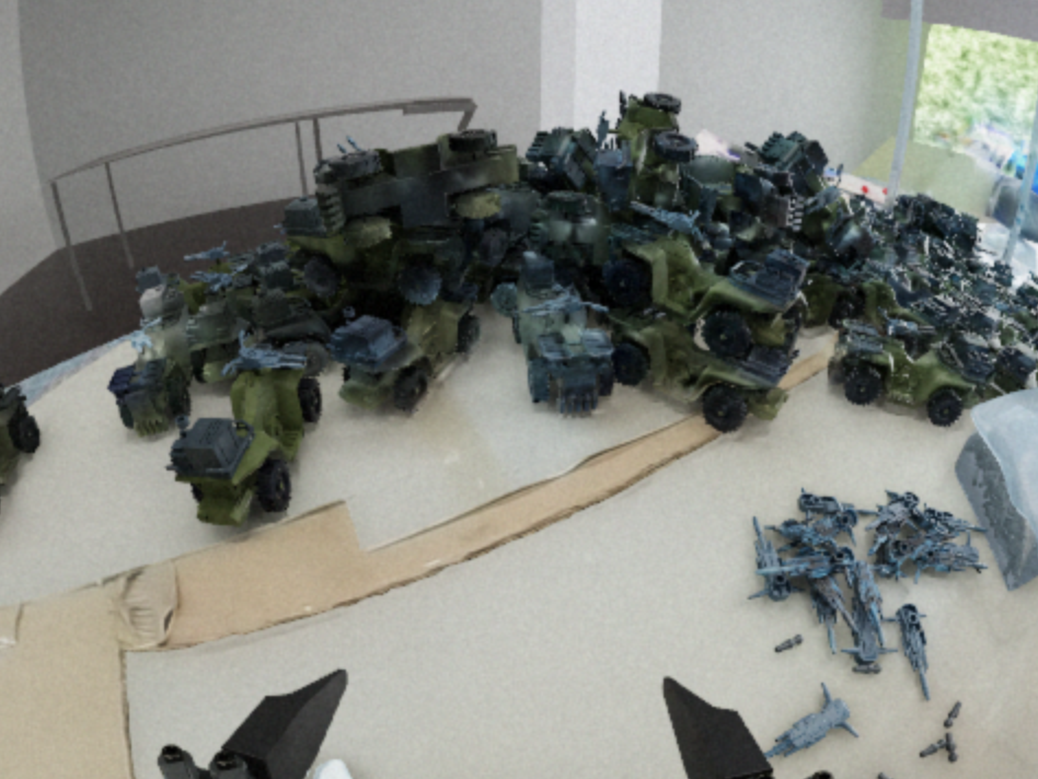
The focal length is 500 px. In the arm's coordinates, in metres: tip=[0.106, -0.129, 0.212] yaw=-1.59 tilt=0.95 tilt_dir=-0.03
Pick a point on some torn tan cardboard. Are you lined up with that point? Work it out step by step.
Torn tan cardboard: pixel (296, 559)
Where the gripper would land if lowered straight down: (513, 750)
Error right in the picture ≈ -0.165 m
Error up in the picture ≈ 0.125 m
Picture right, in the arm's axes = (cos(yaw), sin(yaw)) = (cos(-1.59), sin(-1.59)) = (-0.019, -1.000)
Picture up, in the arm's axes = (-sin(yaw), cos(yaw)) = (1.000, -0.019)
Move = error right * picture right + error up * picture up = -0.165 * (-0.019, -1.000) + 0.125 * (1.000, -0.019) = (0.128, 0.163) m
Goal = tip + move = (0.106, -0.129) + (0.128, 0.163) = (0.234, 0.034) m
Distance to move = sqrt(0.128^2 + 0.163^2) = 0.207 m
Lined up (within 0.02 m)? 0.207 >= 0.02, so no
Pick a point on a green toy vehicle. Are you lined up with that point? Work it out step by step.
Green toy vehicle: pixel (255, 458)
Where the gripper would land if lowered straight down: (513, 750)
Error right in the picture ≈ -0.198 m
Error up in the picture ≈ 0.170 m
Picture right, in the arm's axes = (cos(yaw), sin(yaw)) = (cos(-1.59), sin(-1.59)) = (-0.019, -1.000)
Picture up, in the arm's axes = (-sin(yaw), cos(yaw)) = (1.000, -0.019)
Move = error right * picture right + error up * picture up = -0.198 * (-0.019, -1.000) + 0.170 * (1.000, -0.019) = (0.174, 0.195) m
Goal = tip + move = (0.106, -0.129) + (0.174, 0.195) = (0.280, 0.066) m
Distance to move = sqrt(0.174^2 + 0.195^2) = 0.261 m
Lined up (within 0.02 m)? 0.261 >= 0.02, so no
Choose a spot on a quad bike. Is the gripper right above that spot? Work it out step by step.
Quad bike: pixel (342, 202)
Where the gripper would land if lowered straight down: (513, 750)
Error right in the picture ≈ -0.159 m
Error up in the picture ≈ 0.348 m
Picture right, in the arm's axes = (cos(yaw), sin(yaw)) = (cos(-1.59), sin(-1.59)) = (-0.019, -1.000)
Picture up, in the arm's axes = (-sin(yaw), cos(yaw)) = (1.000, -0.019)
Move = error right * picture right + error up * picture up = -0.159 * (-0.019, -1.000) + 0.348 * (1.000, -0.019) = (0.351, 0.152) m
Goal = tip + move = (0.106, -0.129) + (0.351, 0.152) = (0.457, 0.023) m
Distance to move = sqrt(0.351^2 + 0.152^2) = 0.382 m
Lined up (within 0.02 m)? 0.382 >= 0.02, so no
